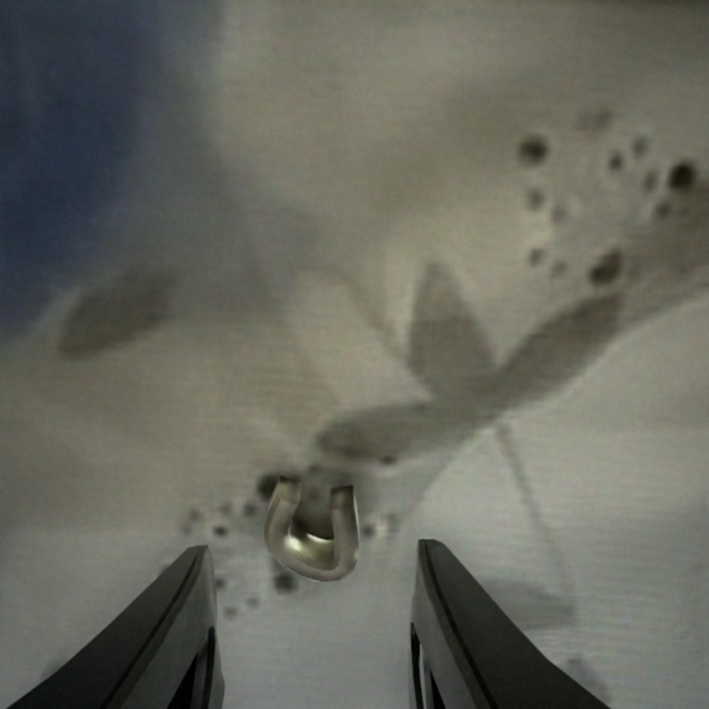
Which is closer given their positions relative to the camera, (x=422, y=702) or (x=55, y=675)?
(x=55, y=675)

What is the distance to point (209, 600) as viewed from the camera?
0.291 ft

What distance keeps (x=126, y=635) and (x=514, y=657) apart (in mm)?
43

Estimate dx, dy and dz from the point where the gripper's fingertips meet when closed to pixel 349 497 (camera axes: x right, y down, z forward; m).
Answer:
(0.006, -0.010, 0.011)

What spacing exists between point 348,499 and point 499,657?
47mm

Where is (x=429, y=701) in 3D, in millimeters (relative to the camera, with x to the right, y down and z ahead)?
(11, 50, 88)

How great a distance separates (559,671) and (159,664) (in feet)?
0.14

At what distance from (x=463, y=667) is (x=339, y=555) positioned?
4.8 cm

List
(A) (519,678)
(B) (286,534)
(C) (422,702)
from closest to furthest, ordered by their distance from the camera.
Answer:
(A) (519,678)
(C) (422,702)
(B) (286,534)

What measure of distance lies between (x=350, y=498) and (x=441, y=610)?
0.118 feet

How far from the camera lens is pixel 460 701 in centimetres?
6.2

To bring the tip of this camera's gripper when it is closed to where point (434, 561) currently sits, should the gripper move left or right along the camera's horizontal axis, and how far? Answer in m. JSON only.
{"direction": "right", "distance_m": 0.019}

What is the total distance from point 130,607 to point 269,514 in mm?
33

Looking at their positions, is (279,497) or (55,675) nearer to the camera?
(55,675)

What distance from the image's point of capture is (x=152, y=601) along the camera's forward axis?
0.08m

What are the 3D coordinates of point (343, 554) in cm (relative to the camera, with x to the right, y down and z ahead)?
(-0.2, 3.5, 10.7)

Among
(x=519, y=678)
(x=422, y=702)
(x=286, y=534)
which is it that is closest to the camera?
(x=519, y=678)

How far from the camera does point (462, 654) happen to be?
6.4cm

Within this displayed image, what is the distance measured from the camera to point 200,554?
0.301 feet

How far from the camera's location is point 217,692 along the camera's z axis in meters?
0.09

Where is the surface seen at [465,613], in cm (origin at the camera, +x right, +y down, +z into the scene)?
(1.3, 3.1, 7.4)

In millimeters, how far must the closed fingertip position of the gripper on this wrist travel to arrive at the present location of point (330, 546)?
16

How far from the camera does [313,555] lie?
0.11 meters

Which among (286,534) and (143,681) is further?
(286,534)

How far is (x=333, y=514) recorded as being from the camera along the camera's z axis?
0.10 metres

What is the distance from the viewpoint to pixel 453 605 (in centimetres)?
7.6
